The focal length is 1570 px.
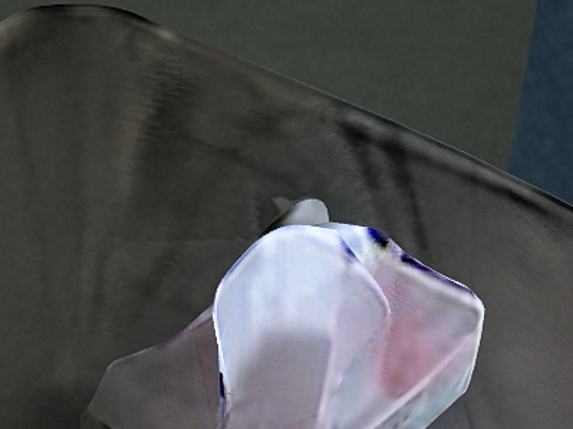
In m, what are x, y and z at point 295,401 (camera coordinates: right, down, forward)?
(0.003, 0.058, 0.490)

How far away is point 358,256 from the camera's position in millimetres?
517

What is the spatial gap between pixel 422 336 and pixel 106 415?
105 millimetres

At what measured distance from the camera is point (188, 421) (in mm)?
490

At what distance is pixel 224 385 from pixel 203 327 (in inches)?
1.72

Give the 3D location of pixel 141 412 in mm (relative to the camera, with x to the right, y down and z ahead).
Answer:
(-45, 62, 491)

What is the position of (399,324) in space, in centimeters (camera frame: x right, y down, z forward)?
(3.7, 3.6, 50.8)

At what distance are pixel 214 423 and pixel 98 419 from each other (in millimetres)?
39

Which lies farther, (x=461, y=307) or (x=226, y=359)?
(x=461, y=307)

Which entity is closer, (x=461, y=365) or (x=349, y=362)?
(x=349, y=362)

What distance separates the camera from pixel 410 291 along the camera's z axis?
517mm

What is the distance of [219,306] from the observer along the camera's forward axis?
0.46m

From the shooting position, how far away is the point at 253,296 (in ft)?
1.61

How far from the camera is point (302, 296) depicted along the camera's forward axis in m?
0.50

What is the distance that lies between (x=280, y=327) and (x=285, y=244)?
0.03m

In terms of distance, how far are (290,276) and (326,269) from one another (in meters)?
0.01

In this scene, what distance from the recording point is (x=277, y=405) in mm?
489

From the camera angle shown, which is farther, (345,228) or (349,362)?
(345,228)

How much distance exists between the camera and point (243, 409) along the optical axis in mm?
481

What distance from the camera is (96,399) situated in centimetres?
49.7
